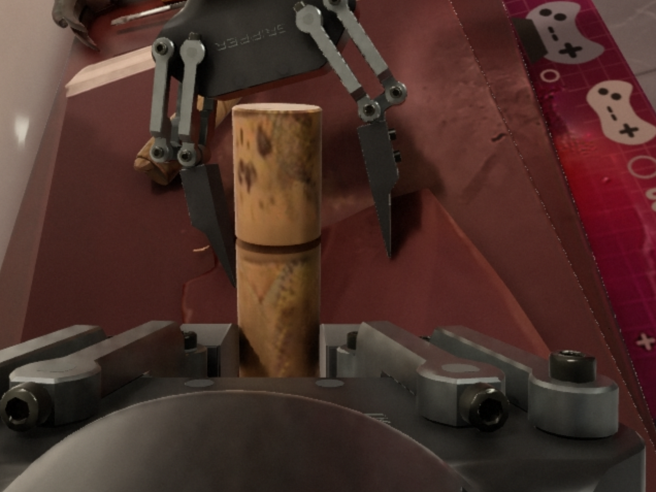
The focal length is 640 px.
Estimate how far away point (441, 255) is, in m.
0.283
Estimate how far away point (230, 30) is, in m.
0.277
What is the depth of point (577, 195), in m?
0.306
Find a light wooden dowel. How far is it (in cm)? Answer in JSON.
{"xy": [290, 330], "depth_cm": 17.0}
